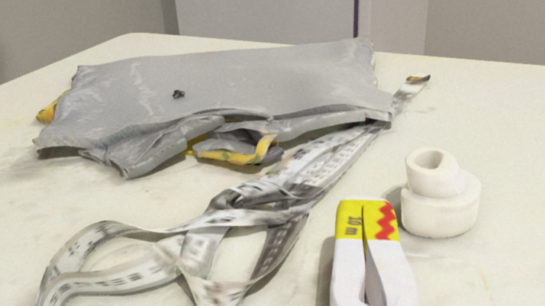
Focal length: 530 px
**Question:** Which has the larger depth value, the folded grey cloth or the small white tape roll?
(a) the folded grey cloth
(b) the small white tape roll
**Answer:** (a)

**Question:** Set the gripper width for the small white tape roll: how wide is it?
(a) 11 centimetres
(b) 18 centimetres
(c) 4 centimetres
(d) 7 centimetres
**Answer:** (c)

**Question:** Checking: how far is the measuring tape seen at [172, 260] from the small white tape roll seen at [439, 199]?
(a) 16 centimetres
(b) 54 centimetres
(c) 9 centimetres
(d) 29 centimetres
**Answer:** (a)

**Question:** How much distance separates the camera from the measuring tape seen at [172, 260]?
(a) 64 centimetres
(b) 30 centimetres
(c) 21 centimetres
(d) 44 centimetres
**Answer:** (b)

